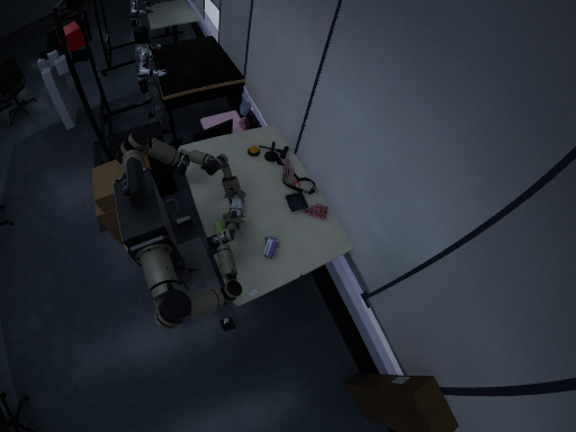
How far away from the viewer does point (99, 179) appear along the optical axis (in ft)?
4.103

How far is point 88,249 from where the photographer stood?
6.463 feet

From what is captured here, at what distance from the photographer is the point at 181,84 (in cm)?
202.5

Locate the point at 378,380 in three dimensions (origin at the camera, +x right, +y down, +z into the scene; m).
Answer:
(0.603, 1.097, 1.460)

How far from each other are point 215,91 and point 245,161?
0.954m

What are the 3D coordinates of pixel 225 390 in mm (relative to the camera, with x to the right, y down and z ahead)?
(-473, 1326, 1672)

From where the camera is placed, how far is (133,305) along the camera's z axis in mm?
1845

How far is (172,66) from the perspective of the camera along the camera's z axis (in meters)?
2.160

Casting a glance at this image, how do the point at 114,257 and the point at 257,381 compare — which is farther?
the point at 114,257

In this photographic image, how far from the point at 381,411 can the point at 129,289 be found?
2.139 meters

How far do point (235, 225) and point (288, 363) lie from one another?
1.271 meters

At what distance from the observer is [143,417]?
141.3cm

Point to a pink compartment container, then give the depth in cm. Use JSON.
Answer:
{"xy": [314, 212], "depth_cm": 160.2}

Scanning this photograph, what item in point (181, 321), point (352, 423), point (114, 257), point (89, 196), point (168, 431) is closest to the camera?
point (181, 321)

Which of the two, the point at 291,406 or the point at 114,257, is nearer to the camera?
the point at 291,406

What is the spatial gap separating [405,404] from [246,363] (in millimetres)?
1204

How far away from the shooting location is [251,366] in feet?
5.924

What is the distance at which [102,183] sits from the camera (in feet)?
4.073
